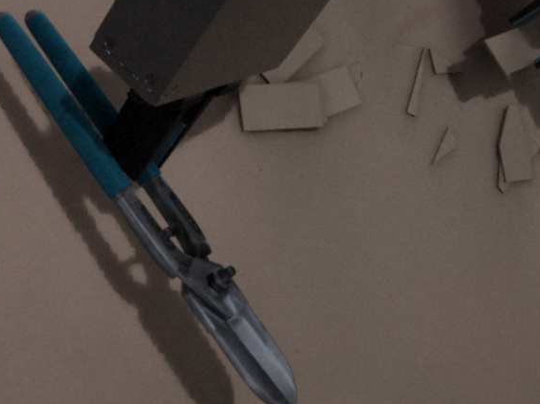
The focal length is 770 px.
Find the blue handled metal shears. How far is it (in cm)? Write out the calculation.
Pixel: (202, 291)
Edges: (2, 11), (297, 401)
Span in the image = sqrt((297 - 2)^2 + (401 - 11)^2) = 489 px
Real span ≈ 27.7 cm
Distance = focal length * real span / span in the image = 770 * 27.7 / 489 = 43.6 cm
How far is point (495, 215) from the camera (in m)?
0.711
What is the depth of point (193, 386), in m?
0.526
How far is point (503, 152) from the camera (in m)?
0.726
